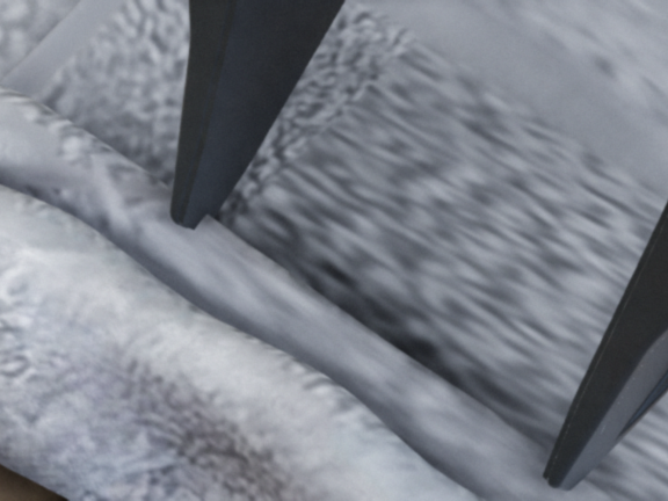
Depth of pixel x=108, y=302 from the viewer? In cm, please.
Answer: ~57.4 cm
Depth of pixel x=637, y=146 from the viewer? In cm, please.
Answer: ~61.9 cm
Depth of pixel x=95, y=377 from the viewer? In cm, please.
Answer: ~57.8 cm
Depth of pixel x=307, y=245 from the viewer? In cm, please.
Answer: ~60.8 cm
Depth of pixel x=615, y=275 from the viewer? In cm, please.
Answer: ~60.5 cm
